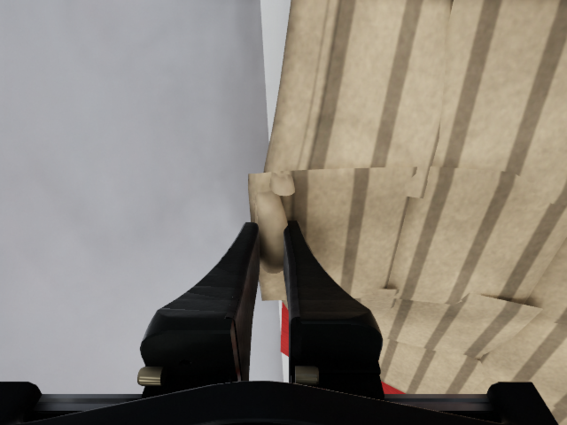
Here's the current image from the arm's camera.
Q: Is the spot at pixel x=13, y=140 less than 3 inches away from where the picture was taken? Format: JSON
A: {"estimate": false}
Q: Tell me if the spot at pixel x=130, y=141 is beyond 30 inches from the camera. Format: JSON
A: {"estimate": false}
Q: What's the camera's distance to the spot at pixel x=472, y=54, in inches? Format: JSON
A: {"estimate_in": 5.3}
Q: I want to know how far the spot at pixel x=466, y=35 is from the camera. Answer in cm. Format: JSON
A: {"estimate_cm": 13.3}
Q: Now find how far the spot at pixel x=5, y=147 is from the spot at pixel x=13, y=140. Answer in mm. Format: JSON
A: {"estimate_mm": 6}
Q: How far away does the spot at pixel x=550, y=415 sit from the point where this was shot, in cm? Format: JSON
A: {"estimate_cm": 8.3}
